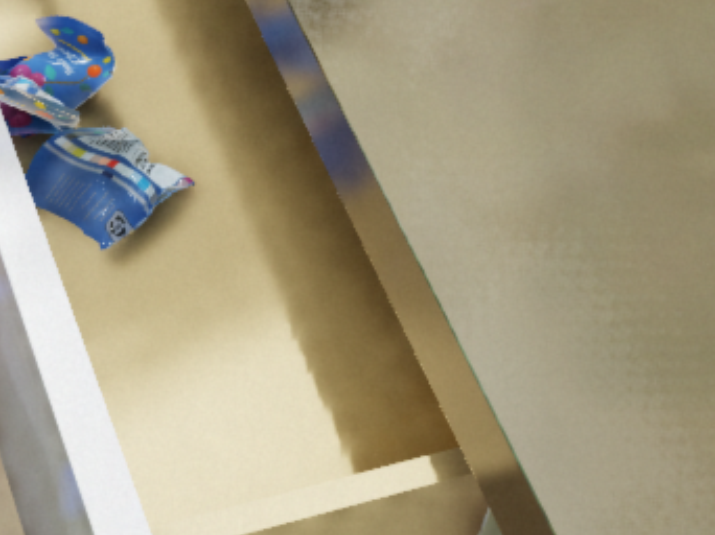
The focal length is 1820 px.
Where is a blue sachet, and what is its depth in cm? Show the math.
Position in the image: (113, 203)
Endpoints: (47, 140), (146, 218)
Apparent size = √((146 - 47)² + (218 - 140)²) = 126 px
True size ≈ 6.0 cm
Distance from the camera = focal length · true size / apparent size = 1820 · 6.0 / 126 = 86.7 cm
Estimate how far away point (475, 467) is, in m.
0.645
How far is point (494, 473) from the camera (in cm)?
63.0
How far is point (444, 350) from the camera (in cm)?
65.1
